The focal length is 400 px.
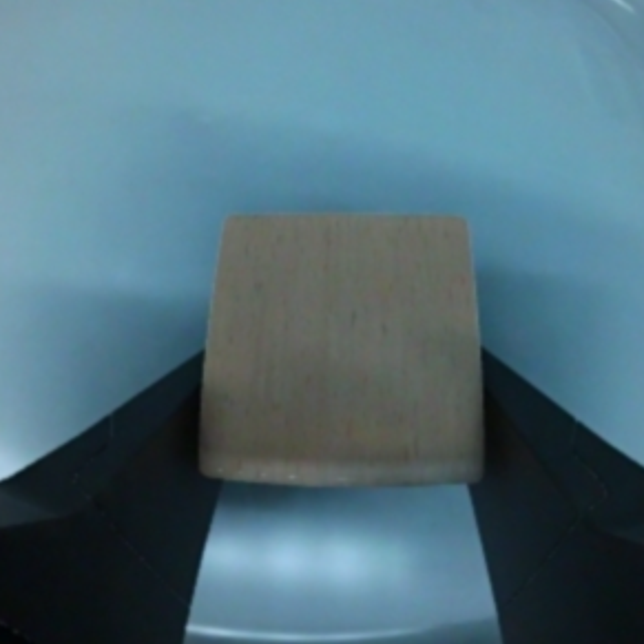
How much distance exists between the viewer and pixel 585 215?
0.452 ft

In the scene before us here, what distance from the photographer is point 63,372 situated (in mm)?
112

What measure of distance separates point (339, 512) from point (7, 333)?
4.98 inches

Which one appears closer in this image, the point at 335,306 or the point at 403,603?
the point at 335,306

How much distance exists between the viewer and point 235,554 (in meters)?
0.108

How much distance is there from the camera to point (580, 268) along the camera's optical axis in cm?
13.3

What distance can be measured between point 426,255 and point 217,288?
3.5 cm

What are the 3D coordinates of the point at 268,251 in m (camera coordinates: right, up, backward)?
(-0.009, 0.012, -0.067)

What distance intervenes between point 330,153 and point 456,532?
0.446 feet

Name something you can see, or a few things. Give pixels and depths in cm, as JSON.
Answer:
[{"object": "wooden cube", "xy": [291, 395], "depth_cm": 6.1}]

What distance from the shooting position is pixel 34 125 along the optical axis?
0.406 feet

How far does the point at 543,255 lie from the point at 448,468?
0.111 m

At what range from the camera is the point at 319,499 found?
114 millimetres

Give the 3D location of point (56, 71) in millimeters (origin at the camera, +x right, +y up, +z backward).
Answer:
(-125, 107, -128)

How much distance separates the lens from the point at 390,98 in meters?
0.138

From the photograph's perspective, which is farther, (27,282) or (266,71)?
(266,71)

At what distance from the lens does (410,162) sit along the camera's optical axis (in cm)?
13.4
